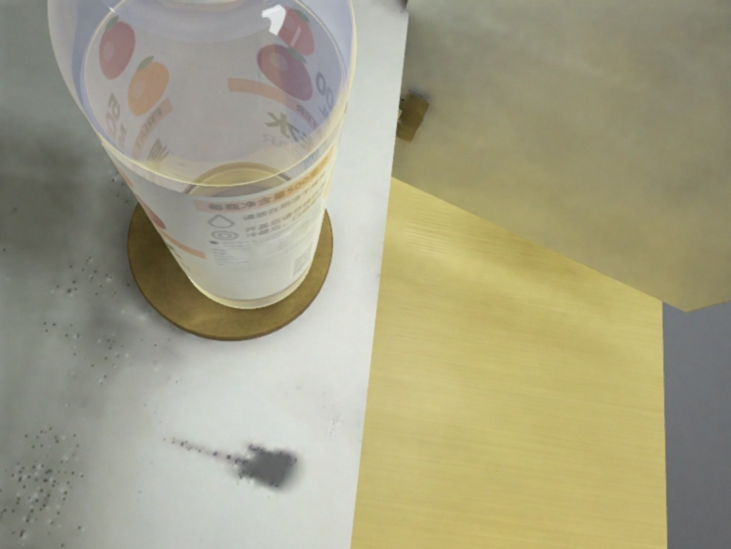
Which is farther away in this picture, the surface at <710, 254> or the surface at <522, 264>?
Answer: The surface at <522, 264> is deeper.
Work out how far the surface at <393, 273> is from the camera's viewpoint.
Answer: It's roughly 62 centimeters from the lens.
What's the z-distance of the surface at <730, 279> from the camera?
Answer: It's 44 centimeters away.
